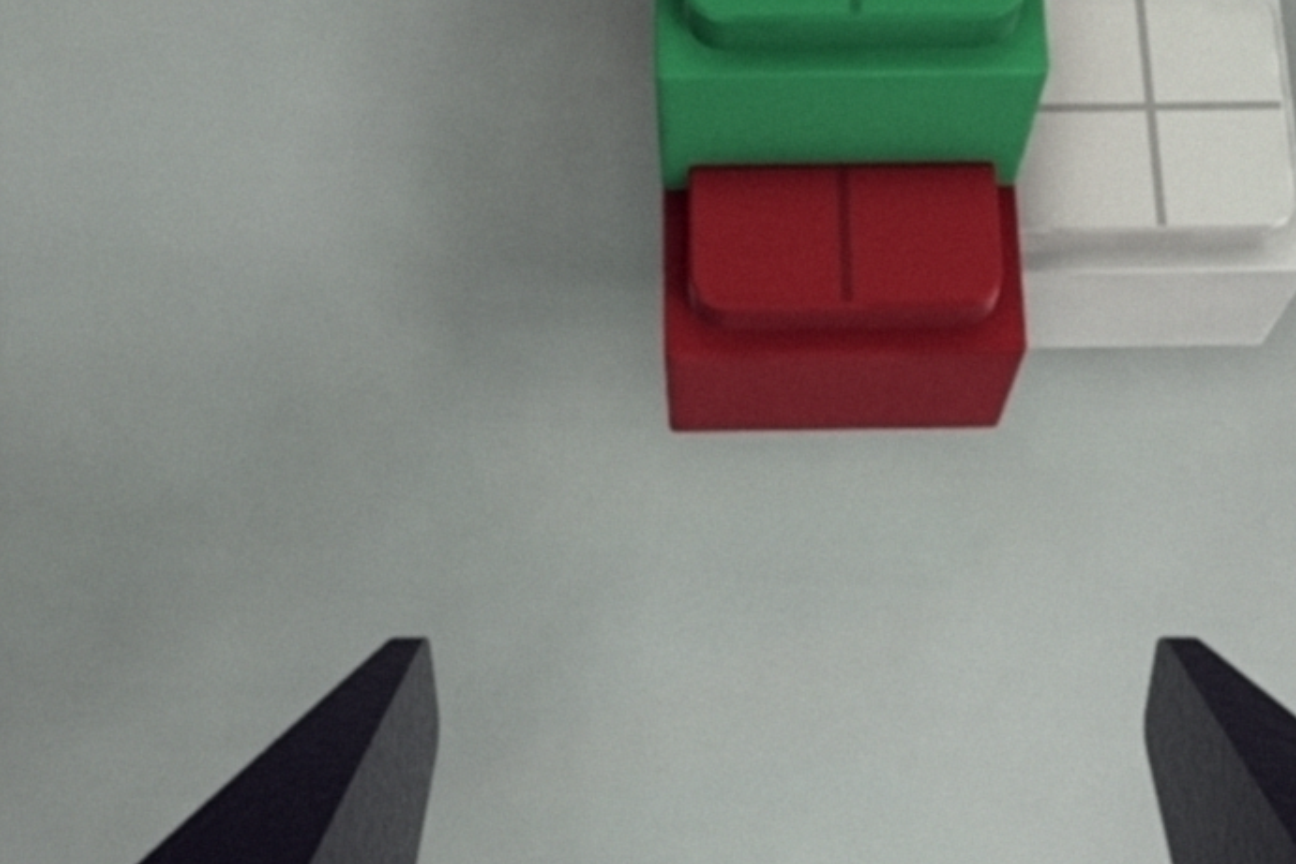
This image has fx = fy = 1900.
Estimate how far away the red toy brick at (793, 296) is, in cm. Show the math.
True size ≈ 3.1 cm
Edges: (664, 298), (1023, 293)
Size in the image = √((1023 − 664)² + (298 − 293)²) = 359 px
Depth = focal length × true size / size in the image = 1900 × 3.1 / 359 = 16.4 cm
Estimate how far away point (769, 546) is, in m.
0.247
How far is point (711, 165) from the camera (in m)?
0.164
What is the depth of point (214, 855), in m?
0.108
